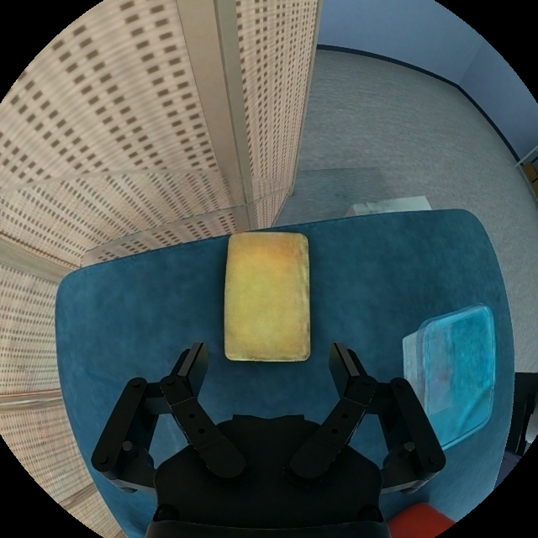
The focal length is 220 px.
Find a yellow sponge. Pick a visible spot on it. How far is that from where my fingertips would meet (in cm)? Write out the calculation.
Where the fingertips would meet: pixel (268, 350), depth ~ 14.5 cm
Yellow sponge: pixel (253, 324), depth ~ 16.7 cm
Ahead = object depth - fingertip depth = 16.7 - 14.5 = 2.2 cm
Right of the fingertips ~ -1.2 cm
Down from the fingertips ~ -1.4 cm
Straight-line distance = sqrt(ahead**2 + right**2 + down**2) = sqrt(2.2**2 + (-1.2)**2 + (-1.4)**2) = 2.9 cm
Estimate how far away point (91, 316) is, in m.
0.197
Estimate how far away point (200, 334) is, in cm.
19.6
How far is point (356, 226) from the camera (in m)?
0.227
